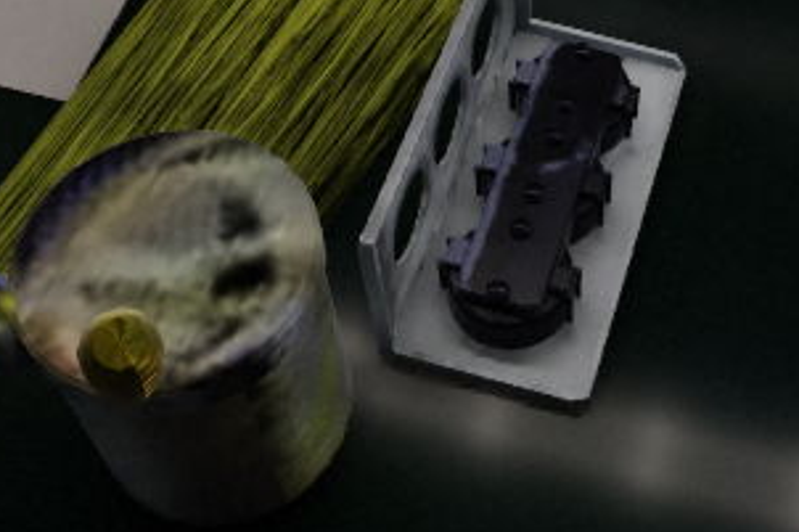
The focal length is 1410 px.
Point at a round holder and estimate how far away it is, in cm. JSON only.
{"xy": [125, 218], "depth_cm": 47.4}
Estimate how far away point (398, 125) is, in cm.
64.2
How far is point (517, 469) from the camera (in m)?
0.546
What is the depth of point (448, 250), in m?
0.576
